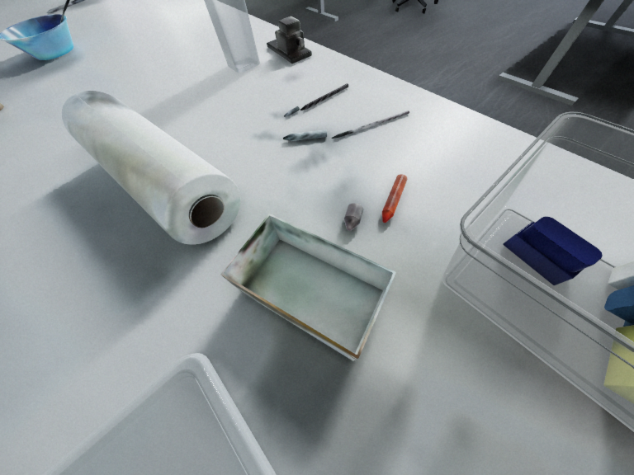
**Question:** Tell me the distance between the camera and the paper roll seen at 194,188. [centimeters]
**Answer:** It's 25.1 cm away.

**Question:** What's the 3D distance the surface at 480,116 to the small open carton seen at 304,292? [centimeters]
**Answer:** Just about 43.2 cm.

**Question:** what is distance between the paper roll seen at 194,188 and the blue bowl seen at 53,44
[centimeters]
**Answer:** Close to 87.4 cm.

